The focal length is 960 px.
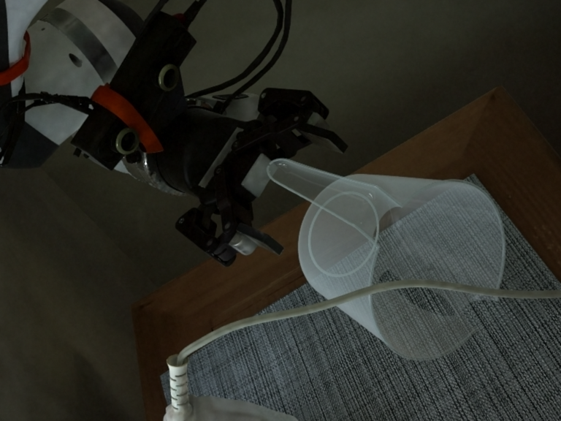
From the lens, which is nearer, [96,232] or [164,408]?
[164,408]

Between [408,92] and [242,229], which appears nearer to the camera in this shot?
[242,229]

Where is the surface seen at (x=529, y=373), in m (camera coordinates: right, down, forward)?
(0.175, 0.115, 0.676)

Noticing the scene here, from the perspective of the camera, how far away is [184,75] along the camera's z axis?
3.697ft

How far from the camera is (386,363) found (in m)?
0.747

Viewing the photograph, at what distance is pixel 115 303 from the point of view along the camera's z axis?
45.07 inches

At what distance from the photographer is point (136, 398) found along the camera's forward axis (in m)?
1.051

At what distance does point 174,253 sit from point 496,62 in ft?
1.595

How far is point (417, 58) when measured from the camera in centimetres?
118.0

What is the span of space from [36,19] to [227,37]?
0.215 metres

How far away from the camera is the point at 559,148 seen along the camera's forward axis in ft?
4.313

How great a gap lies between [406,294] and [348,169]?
0.493m

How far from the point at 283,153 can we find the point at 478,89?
1.720 ft

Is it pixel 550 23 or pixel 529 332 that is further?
pixel 550 23

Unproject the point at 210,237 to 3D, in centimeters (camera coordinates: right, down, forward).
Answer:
(-5.4, 2.1, 73.9)

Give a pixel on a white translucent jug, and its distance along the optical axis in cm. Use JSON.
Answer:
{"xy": [359, 232], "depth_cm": 68.3}

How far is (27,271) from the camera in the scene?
3.203ft

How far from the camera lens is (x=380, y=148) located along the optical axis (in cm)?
125.1

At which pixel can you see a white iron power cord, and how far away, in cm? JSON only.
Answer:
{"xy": [554, 292], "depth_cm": 64.5}
